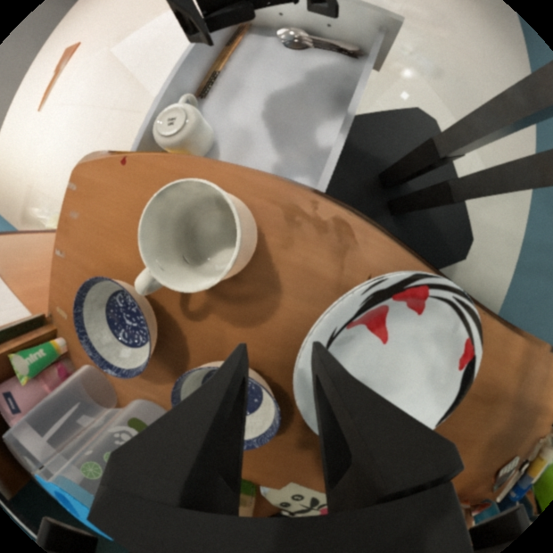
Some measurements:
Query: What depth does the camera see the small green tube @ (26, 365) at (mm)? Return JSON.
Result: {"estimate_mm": 209}
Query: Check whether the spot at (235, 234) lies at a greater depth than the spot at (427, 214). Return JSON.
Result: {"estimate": false}
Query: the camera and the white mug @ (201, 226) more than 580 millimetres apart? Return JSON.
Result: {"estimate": false}
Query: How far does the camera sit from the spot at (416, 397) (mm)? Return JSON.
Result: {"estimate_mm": 251}
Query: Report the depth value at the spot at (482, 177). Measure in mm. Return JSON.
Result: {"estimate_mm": 285}
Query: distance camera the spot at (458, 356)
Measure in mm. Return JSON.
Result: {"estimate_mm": 226}
